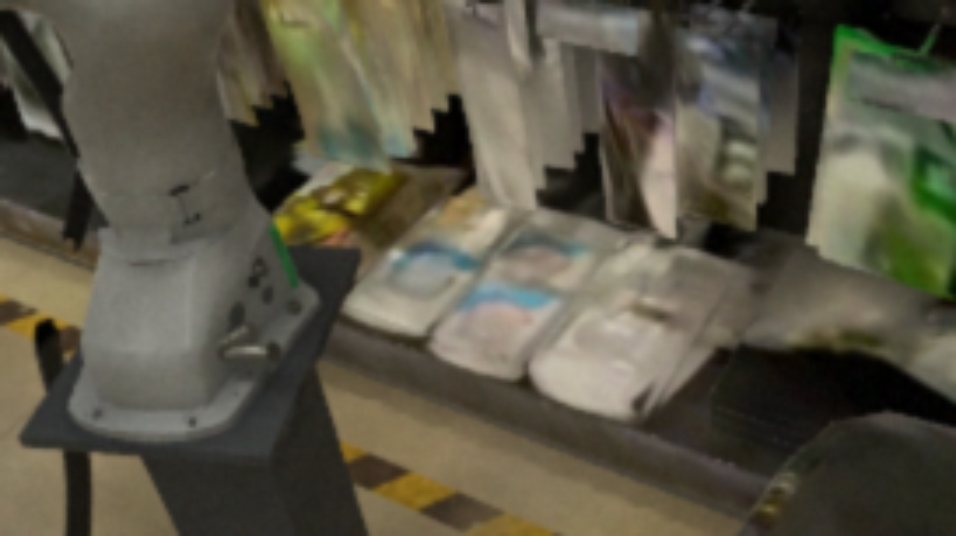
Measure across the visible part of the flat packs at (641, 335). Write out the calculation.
Real size ≈ 15.4 cm
Endpoints: (577, 296), (682, 360)
Apparent size = √((682 − 577)² + (360 − 296)²) = 123 px
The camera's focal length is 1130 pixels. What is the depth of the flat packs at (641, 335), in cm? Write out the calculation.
Depth = focal length × real size / apparent size = 1130 × 15.4 / 123 = 141.5 cm
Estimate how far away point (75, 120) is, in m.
0.80
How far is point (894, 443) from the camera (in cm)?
94.2
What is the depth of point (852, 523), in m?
0.99
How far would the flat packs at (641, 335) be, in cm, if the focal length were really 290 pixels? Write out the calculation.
Depth = focal length × real size / apparent size = 290 × 15.4 / 123 = 36.3 cm
